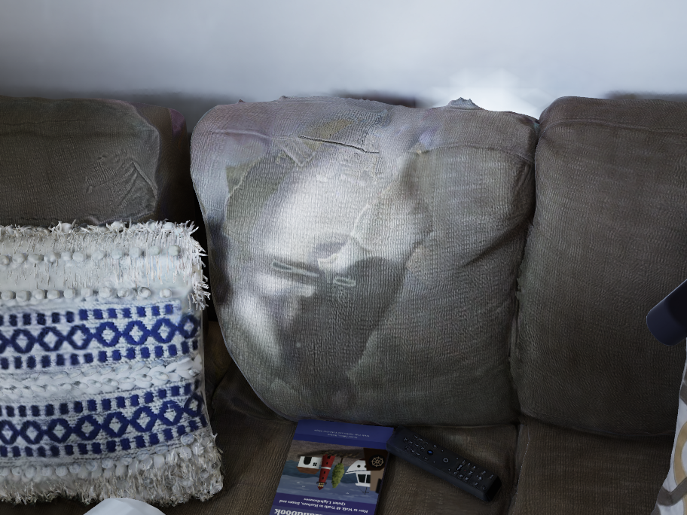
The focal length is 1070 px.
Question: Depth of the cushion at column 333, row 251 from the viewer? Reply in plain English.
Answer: Roughly 156 centimeters from the viewpoint.

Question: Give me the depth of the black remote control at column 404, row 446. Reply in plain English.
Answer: About 163 centimeters.

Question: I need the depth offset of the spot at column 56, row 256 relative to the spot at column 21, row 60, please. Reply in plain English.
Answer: About -30 centimeters.

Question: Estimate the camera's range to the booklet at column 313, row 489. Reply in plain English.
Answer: Roughly 161 centimeters.

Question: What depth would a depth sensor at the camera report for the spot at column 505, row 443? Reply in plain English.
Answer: About 167 centimeters.

